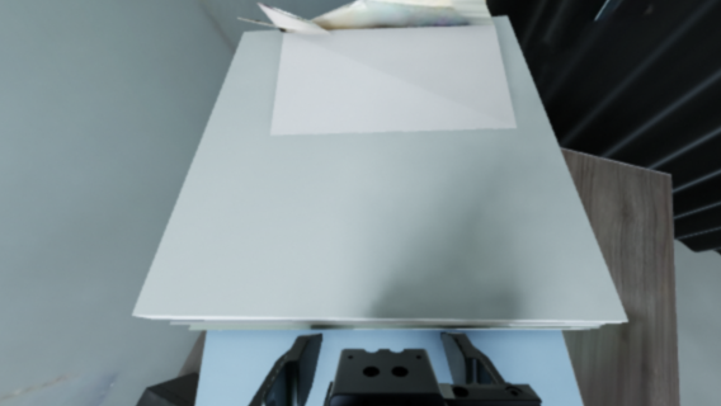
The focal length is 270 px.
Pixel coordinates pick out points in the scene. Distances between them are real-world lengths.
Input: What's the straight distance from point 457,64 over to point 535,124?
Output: About 7.2 cm apart.
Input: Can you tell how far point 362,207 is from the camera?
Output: Approximately 15.9 cm.
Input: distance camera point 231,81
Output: I'd estimate 22.5 cm.
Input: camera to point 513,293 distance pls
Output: 12.8 cm from the camera.
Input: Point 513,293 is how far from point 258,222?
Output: Approximately 14.4 cm.
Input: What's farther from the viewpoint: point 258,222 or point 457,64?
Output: It would be point 457,64.
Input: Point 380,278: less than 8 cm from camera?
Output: nope
